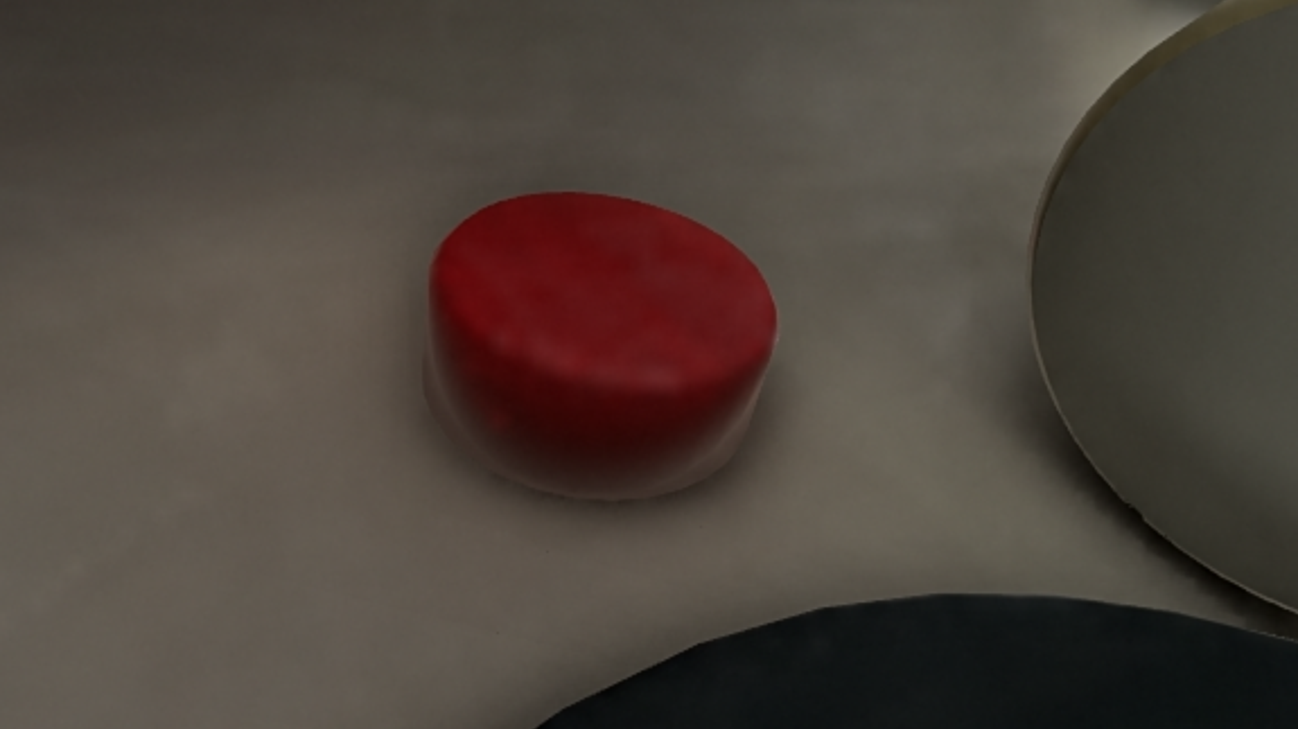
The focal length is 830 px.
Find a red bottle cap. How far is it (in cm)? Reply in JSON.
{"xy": [671, 341], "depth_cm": 7.2}
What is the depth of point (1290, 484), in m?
0.076
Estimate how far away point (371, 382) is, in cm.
7.8
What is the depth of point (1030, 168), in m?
0.182
